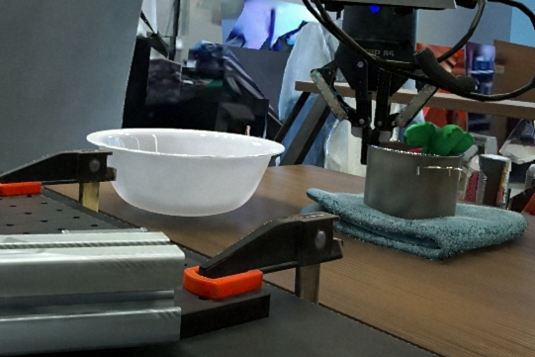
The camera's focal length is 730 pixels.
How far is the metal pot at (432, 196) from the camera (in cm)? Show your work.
Physical span ≈ 8.7 cm
Edges: (366, 174), (457, 188)
Apparent span = √((457 - 366)² + (188 - 174)²) = 92 px
Distance from the camera = focal length × physical span / apparent span = 730 × 8.7 / 92 = 69.0 cm
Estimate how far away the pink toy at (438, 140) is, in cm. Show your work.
Physical span ≈ 2.5 cm
Edges: (437, 155), (440, 128)
Apparent span = √((440 - 437)² + (155 - 128)²) = 27 px
Distance from the camera = focal length × physical span / apparent span = 730 × 2.5 / 27 = 67.6 cm
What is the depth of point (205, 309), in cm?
36.2
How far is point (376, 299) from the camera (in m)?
0.525
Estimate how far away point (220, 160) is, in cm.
69.8
